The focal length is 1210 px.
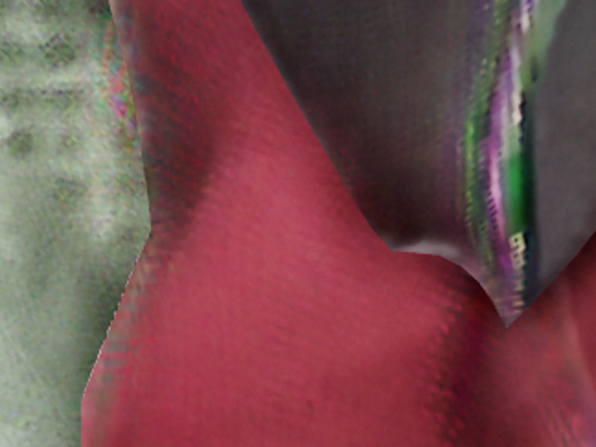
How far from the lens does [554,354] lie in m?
0.095

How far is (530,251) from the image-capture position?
0.092m

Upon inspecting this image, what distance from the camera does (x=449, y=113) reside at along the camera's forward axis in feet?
0.267

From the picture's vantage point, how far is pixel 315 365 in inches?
3.80

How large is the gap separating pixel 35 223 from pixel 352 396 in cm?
3.7

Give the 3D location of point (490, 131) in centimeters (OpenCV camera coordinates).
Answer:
(1.3, -0.6, 8.4)

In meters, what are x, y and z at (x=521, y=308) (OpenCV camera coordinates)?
(0.017, 0.007, 0.094)

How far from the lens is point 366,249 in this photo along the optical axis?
0.323 feet

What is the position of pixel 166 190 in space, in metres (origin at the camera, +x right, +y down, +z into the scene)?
(-0.011, -0.003, 0.102)

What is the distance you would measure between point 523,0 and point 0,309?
6.0 centimetres

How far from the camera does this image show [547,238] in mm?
92

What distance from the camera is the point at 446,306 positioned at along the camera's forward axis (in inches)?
3.79

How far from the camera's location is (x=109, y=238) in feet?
0.377

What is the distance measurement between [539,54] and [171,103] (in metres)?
0.034

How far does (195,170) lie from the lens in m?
0.102

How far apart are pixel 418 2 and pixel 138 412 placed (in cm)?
4.0
